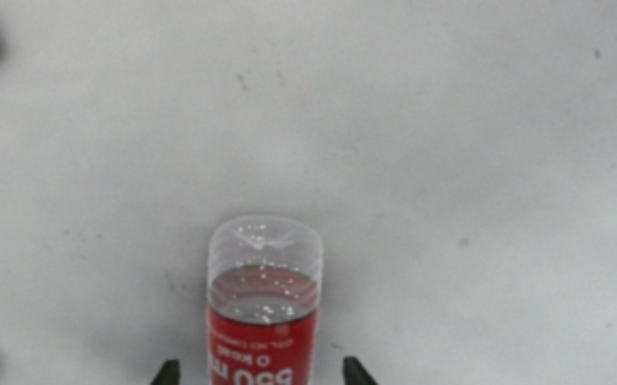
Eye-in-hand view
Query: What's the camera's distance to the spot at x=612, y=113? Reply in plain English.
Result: Along the camera's viewing axis, the spot at x=612, y=113 is 0.223 m out.
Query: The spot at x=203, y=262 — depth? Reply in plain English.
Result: Looking through the camera, the spot at x=203, y=262 is about 0.192 m away.
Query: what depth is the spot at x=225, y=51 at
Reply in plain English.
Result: The depth at the spot at x=225, y=51 is 0.169 m.
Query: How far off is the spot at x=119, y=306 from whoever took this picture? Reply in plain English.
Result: Looking through the camera, the spot at x=119, y=306 is about 0.187 m away.
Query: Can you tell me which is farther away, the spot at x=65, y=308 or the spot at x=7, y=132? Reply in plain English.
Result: Of the spot at x=65, y=308 and the spot at x=7, y=132, the more distant from the viewpoint is the spot at x=65, y=308.
